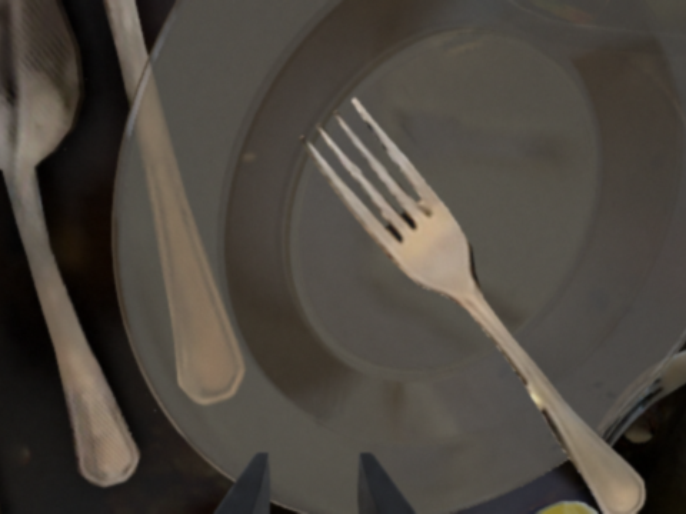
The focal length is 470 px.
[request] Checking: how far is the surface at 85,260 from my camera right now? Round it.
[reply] Approximately 13 centimeters
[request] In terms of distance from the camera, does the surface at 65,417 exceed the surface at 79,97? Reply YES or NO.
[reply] YES
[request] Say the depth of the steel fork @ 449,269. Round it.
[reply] Approximately 16 centimeters
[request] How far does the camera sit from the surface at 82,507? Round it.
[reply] Approximately 15 centimeters
